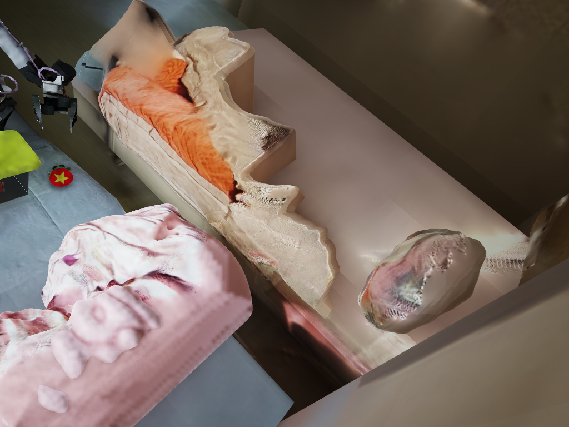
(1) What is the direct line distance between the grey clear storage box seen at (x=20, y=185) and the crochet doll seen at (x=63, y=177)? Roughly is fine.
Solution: 14 centimeters.
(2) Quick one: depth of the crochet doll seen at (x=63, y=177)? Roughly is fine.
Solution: 131 centimeters.
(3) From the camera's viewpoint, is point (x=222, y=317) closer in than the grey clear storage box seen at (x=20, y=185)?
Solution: Yep.
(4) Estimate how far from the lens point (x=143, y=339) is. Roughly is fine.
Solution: 75 centimeters.
